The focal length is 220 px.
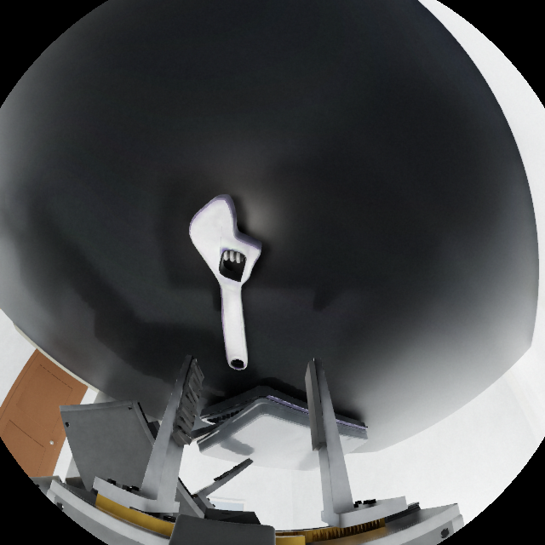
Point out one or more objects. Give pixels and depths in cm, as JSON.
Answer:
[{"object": "silver adjustable wrench", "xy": [214, 230], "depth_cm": 11.3}]

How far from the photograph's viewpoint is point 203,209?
10.6 centimetres

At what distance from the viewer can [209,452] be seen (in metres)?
0.19

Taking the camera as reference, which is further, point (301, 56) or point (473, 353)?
point (473, 353)

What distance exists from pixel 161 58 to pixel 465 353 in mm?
430

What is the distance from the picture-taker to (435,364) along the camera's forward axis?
0.694 feet

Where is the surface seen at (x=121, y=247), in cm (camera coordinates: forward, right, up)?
(12.7, -10.5, 1.8)

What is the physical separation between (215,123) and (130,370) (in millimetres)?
272

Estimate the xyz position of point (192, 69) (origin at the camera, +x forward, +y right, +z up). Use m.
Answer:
(0.074, -0.041, 0.106)

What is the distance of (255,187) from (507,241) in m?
0.24

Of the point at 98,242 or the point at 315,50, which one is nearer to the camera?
the point at 315,50

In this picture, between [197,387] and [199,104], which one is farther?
[197,387]

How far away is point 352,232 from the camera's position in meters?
0.12

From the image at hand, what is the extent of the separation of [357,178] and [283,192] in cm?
4.2

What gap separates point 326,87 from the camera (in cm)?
8.1

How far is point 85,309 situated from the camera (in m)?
0.16

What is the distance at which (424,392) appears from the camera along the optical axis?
25.7cm

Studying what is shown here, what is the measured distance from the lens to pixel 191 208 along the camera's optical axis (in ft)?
0.38
